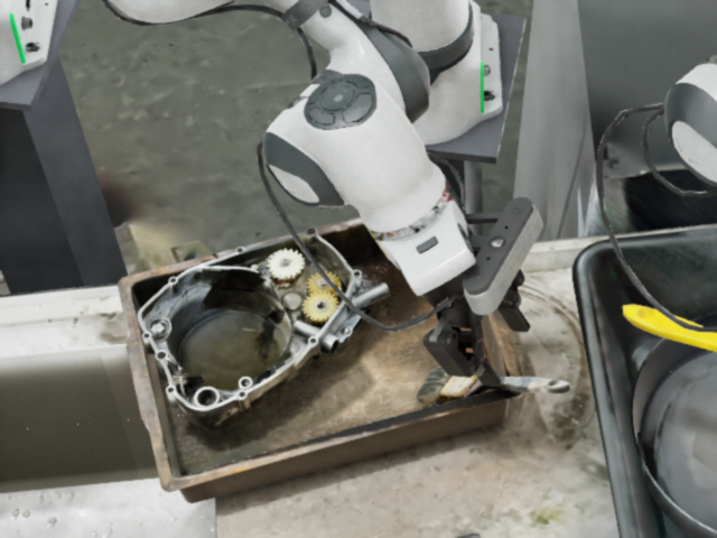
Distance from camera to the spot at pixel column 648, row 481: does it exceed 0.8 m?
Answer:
yes
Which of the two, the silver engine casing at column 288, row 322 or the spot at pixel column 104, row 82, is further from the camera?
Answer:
spot at pixel column 104, row 82
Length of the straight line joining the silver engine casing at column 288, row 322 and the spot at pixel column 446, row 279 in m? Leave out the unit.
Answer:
0.36
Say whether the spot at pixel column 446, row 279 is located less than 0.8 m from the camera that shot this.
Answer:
no
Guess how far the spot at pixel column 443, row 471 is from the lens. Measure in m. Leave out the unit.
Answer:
1.71
